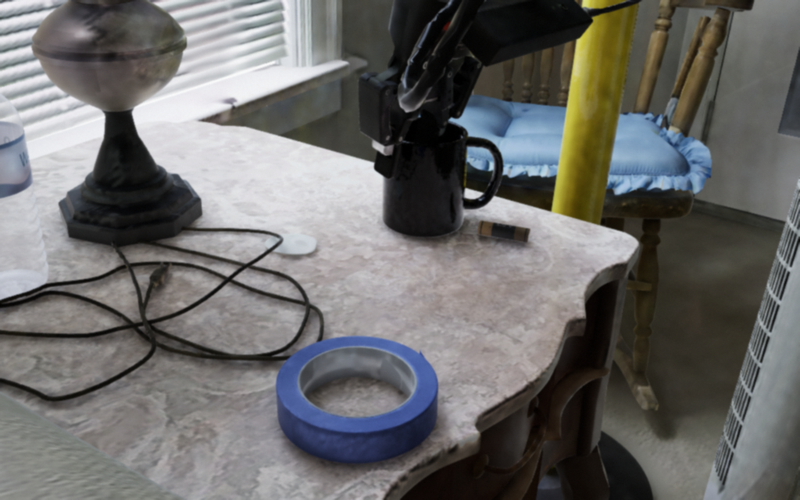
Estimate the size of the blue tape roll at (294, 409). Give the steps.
Actual span ≈ 10.4 cm
Opposite edges: (276, 399), (437, 399)
Span in pixels = 437 - 276 = 161 px
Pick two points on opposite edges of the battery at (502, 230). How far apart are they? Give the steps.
Actual span ≈ 5.1 cm
Opposite edges: (478, 227), (530, 235)
Span in pixels = √((530 - 478)² + (235 - 227)²) = 53 px
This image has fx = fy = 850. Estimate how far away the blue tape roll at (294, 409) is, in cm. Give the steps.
Distance from the camera = focal length × actual span / span in pixels = 850 × 10.4 / 161 = 54.9 cm
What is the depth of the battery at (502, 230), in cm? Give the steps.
Distance from the camera = focal length × actual span / span in pixels = 850 × 5.1 / 53 = 81.8 cm
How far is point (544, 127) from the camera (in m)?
1.452
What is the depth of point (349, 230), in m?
0.831
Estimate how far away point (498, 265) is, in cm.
77.6
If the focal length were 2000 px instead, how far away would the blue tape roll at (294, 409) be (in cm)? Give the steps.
Distance from the camera = focal length × actual span / span in pixels = 2000 × 10.4 / 161 = 129.2 cm
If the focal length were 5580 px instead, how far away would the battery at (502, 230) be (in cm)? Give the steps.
Distance from the camera = focal length × actual span / span in pixels = 5580 × 5.1 / 53 = 536.9 cm
